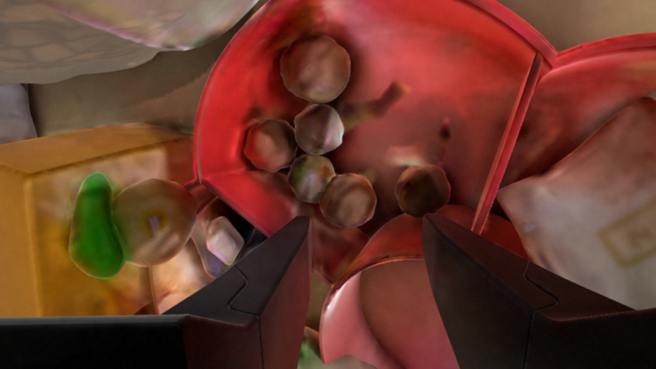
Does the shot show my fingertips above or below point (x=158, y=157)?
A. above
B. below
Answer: B
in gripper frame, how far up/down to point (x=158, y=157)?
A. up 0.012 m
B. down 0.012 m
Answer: B
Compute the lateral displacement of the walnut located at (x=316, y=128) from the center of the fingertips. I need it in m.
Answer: left 0.016 m
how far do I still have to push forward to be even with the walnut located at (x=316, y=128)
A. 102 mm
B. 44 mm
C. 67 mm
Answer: C
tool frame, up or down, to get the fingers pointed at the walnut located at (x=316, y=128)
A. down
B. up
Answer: B
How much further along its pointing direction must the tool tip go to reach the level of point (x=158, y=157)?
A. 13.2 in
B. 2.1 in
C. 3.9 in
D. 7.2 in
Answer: C
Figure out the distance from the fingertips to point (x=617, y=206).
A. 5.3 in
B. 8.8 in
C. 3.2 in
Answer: C
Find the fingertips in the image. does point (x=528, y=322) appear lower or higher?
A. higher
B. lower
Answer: B
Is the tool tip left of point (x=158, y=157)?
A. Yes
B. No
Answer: B
